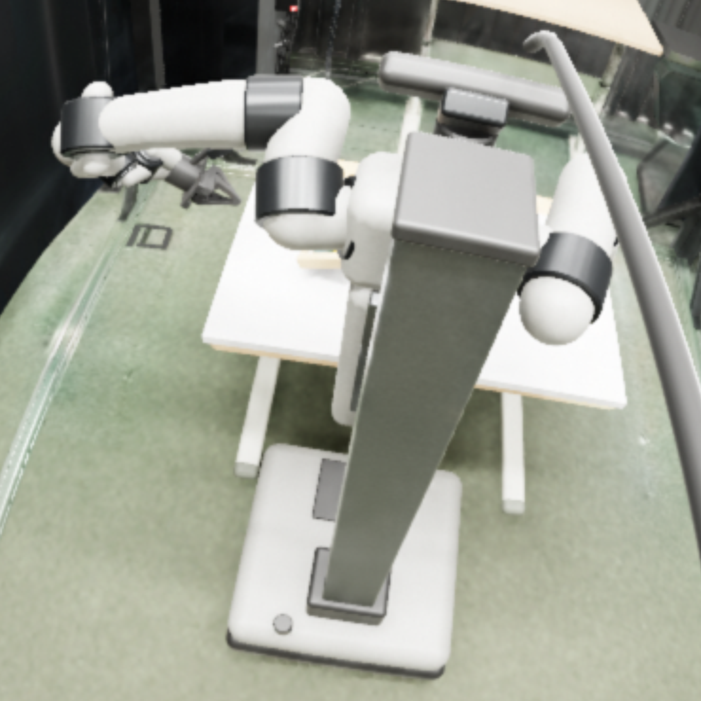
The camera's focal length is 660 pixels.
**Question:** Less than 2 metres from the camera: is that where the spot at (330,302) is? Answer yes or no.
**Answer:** yes

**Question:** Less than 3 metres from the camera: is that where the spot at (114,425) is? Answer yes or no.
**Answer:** yes

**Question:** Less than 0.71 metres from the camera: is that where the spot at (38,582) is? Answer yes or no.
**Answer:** no

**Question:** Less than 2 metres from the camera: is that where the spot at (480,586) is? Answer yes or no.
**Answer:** yes

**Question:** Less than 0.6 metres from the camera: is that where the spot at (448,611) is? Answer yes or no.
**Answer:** no

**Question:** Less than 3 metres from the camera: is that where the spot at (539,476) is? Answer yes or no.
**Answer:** yes

